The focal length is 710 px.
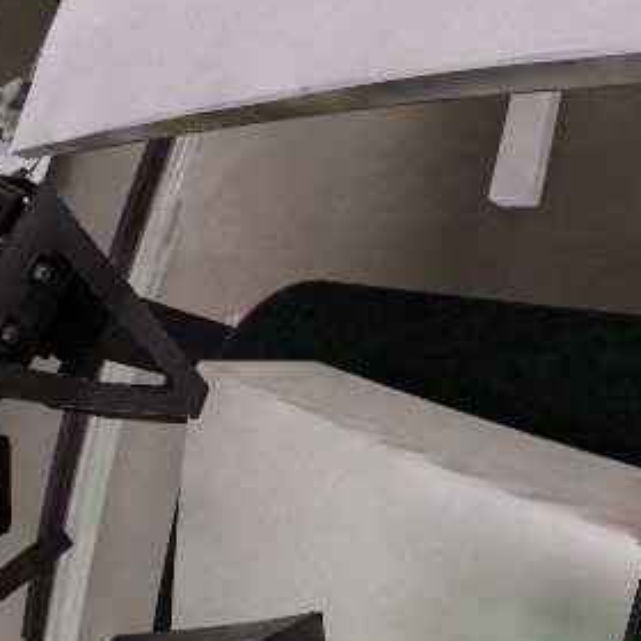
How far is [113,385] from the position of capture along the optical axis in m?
0.21

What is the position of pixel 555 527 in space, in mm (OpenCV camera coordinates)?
(59, 54, 172)

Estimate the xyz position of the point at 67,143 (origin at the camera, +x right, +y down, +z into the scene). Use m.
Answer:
(-0.176, -0.116, 0.460)

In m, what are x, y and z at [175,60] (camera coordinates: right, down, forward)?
(-0.081, -0.136, 0.360)

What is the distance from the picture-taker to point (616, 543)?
0.16 m

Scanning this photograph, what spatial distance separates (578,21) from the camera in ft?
0.61

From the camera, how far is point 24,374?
203 mm

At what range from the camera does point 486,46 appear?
209 mm

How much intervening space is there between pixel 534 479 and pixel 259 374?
0.13m

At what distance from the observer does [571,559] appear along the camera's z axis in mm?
167

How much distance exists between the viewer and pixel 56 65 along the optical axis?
51.7 cm

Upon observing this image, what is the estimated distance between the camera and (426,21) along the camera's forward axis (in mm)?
231

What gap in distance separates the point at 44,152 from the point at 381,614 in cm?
43.6

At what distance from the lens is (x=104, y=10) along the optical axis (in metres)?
0.47
